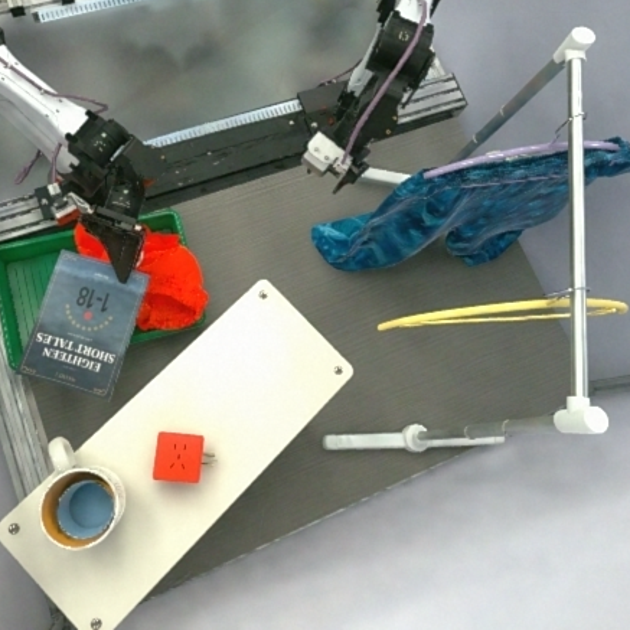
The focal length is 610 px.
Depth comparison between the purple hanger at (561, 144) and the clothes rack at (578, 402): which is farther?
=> The purple hanger.
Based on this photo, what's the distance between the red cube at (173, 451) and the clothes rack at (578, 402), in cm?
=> About 50.4cm.
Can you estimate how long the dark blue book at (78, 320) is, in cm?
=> About 20.8cm.
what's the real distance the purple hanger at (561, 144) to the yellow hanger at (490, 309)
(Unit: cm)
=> About 28.8cm.
